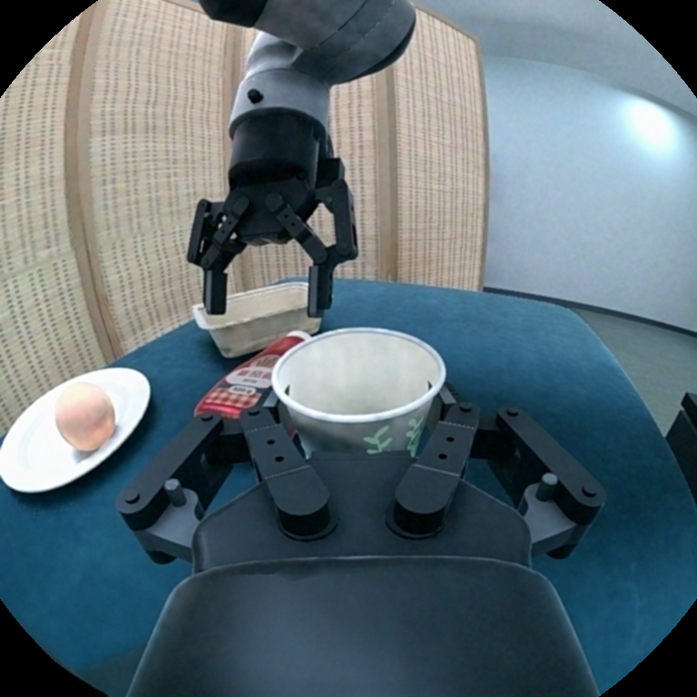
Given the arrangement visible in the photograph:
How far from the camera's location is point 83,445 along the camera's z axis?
16.5 centimetres

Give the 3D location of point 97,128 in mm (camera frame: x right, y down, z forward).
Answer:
(-572, -501, 360)

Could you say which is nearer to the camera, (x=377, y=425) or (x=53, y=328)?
(x=377, y=425)

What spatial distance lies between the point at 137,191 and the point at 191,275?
297mm

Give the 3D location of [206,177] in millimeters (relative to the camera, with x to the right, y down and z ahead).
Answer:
(-422, -508, 707)

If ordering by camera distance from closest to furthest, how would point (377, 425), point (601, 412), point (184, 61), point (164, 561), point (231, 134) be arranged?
point (164, 561) → point (377, 425) → point (231, 134) → point (601, 412) → point (184, 61)

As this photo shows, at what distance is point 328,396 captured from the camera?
0.168 meters

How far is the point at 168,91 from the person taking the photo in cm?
47.4

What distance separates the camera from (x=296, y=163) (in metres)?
0.188

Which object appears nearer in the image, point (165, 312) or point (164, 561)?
point (164, 561)

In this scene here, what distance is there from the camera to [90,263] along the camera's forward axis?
1.528 ft

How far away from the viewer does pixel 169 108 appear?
504 millimetres

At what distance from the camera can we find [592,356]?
0.323 meters

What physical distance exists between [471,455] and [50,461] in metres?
0.337

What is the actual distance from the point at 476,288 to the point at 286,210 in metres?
1.049

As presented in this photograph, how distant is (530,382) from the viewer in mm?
280

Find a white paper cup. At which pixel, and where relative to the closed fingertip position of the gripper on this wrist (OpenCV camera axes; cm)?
[346,380], offset (-0.7, -0.4, 1.6)

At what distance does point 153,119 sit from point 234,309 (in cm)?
63.5
